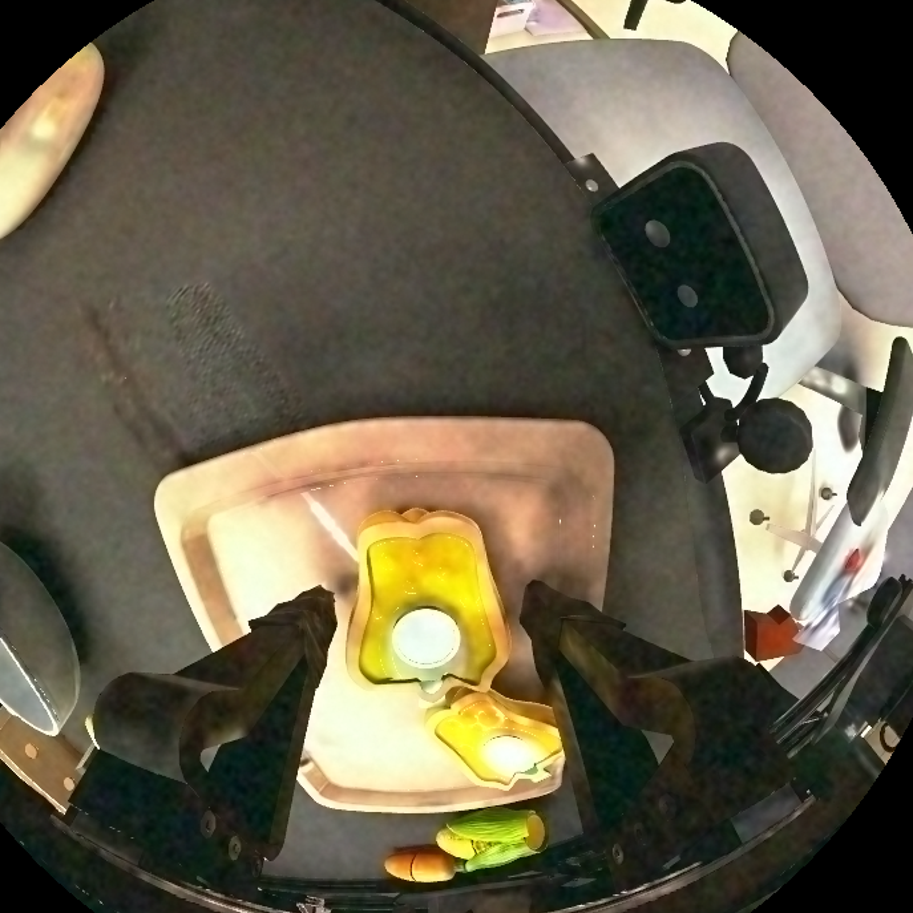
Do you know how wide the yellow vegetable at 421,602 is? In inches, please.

1.6 in

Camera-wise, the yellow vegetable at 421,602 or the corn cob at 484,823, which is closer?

the yellow vegetable

